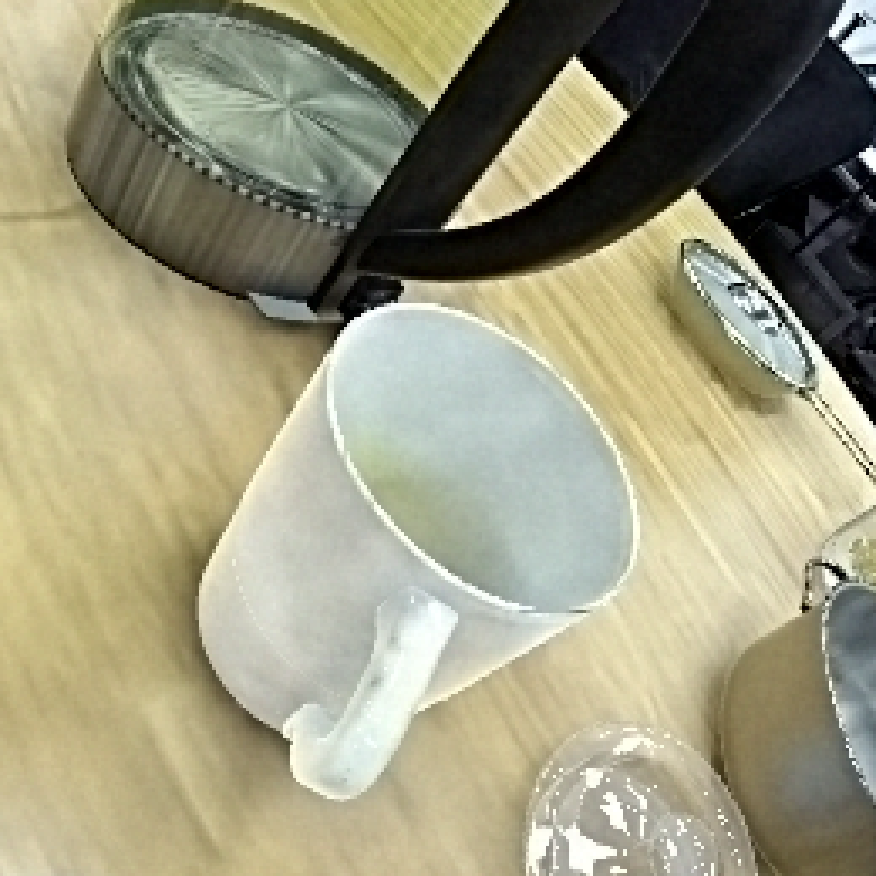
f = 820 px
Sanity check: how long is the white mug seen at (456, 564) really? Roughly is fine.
I'd put the white mug seen at (456, 564) at 4 inches.
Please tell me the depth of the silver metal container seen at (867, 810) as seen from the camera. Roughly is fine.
Around 9 inches.
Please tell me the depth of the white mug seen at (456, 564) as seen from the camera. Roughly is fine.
The white mug seen at (456, 564) sits about 8 inches away.
